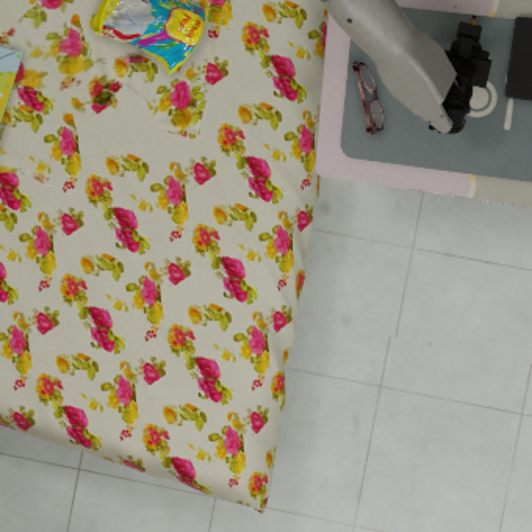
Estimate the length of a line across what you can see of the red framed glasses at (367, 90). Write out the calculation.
True size ~ 13.7 cm
Endpoints: (361, 62), (377, 132)
Apparent size = sqrt((377 - 361)**2 + (132 - 62)**2) = 72 px
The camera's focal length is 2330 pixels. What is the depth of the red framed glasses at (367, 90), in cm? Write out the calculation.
Distance = focal length * true size / apparent size = 2330 * 13.7 / 72 = 443.3 cm
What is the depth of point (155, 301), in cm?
467.2
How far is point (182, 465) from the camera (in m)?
4.668
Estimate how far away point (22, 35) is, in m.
4.705
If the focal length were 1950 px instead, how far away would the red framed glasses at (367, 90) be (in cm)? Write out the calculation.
Distance = focal length * true size / apparent size = 1950 * 13.7 / 72 = 371.0 cm
